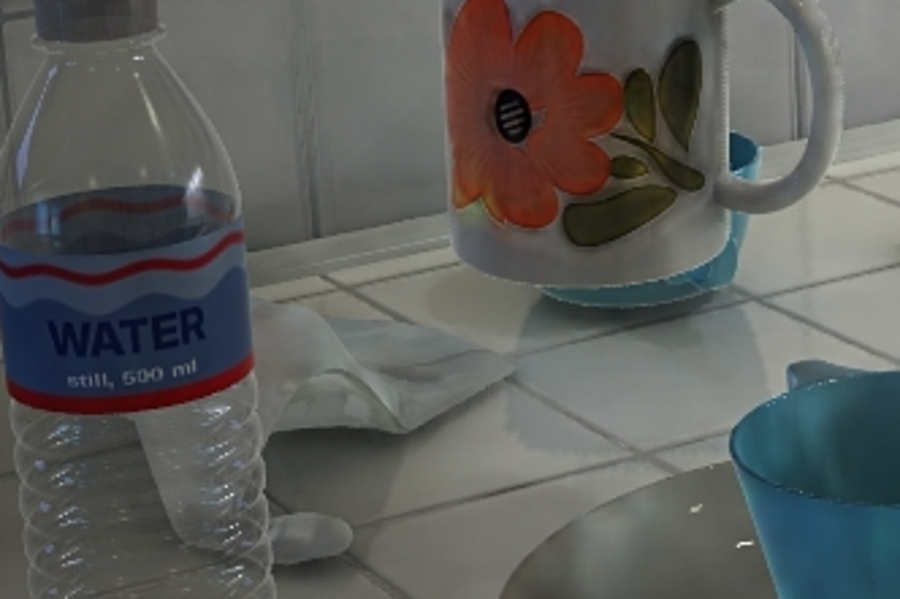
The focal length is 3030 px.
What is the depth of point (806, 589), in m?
0.740
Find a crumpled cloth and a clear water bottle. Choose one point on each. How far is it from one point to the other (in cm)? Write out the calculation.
Crumpled cloth: pixel (426, 364), depth ≈ 103.8 cm
Clear water bottle: pixel (131, 364), depth ≈ 72.7 cm
Offset across the image ≈ 3.8 cm
Depth offset = 103.8 − 72.7 = 31.1 cm
Total distance = √(offset across the image² + depth offset²) = √(3.8² + 31.1²) = 31.3 cm
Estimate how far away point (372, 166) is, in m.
1.174
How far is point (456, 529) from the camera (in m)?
0.906
